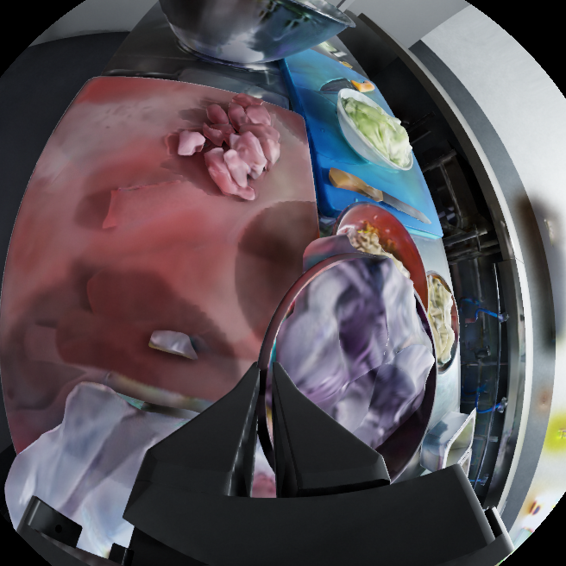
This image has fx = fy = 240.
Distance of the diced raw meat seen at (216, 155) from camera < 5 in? No
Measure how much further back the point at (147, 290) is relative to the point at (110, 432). About 2.4 in
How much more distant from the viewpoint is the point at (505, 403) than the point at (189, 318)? About 20.2 in
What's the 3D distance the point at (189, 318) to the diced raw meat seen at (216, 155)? About 6.0 in
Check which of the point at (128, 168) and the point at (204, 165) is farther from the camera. The point at (204, 165)
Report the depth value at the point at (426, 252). About 17.6 in
